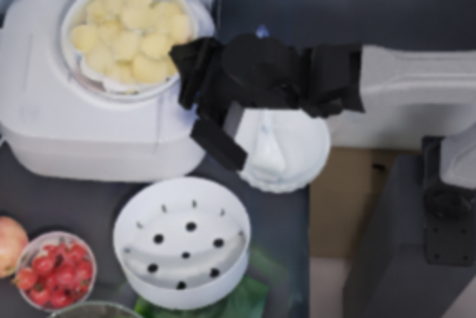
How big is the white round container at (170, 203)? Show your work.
Real span ≈ 19.7 cm
Opposite edges: (113, 243), (249, 243)
Span in pixels = 249 − 113 = 136 px
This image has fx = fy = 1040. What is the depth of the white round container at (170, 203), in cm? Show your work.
Depth = focal length × real span ÷ span in pixels = 1040 × 19.7 ÷ 136 = 150.6 cm
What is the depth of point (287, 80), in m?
1.219
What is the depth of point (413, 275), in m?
1.665
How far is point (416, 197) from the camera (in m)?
1.546
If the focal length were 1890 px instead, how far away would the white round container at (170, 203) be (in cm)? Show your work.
Depth = focal length × real span ÷ span in pixels = 1890 × 19.7 ÷ 136 = 273.8 cm
